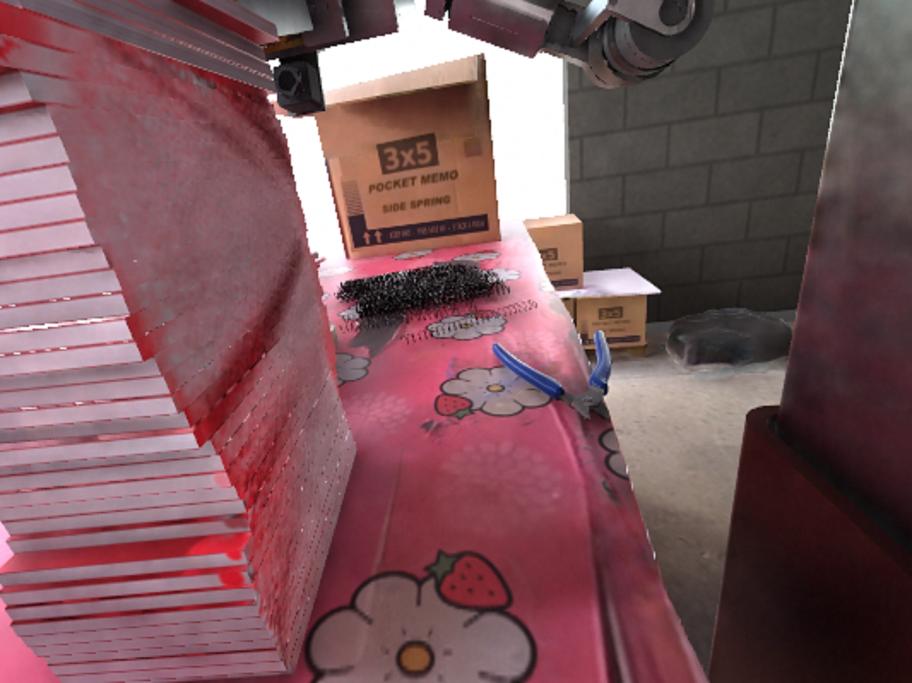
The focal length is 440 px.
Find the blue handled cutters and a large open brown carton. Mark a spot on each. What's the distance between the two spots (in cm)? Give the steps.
Blue handled cutters: pixel (599, 382), depth ≈ 28.5 cm
Large open brown carton: pixel (433, 156), depth ≈ 78.4 cm
Offset in the image plane ≈ 36.7 cm
Depth offset = 78.4 - 28.5 = 49.9 cm
Total distance = √(offset in the image plane² + depth offset²) = √(36.7² + 49.9²) = 61.9 cm
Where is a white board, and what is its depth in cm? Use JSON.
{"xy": [637, 286], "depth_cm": 189.8}
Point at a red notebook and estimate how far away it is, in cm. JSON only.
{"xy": [257, 31], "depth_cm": 17.3}
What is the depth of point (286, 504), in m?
0.165
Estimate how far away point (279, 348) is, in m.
0.180
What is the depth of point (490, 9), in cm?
40.2
